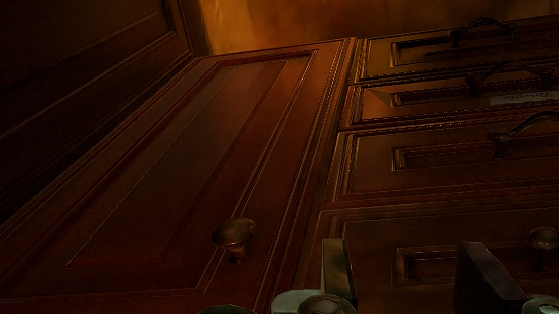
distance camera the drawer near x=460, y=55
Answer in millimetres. 804 mm.
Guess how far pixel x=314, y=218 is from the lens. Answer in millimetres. 464 mm.
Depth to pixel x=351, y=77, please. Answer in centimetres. 78.3 cm.
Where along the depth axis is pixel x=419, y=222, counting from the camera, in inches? 16.0 in.
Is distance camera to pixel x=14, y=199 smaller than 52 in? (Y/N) Y.
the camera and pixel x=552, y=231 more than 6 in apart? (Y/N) Y.
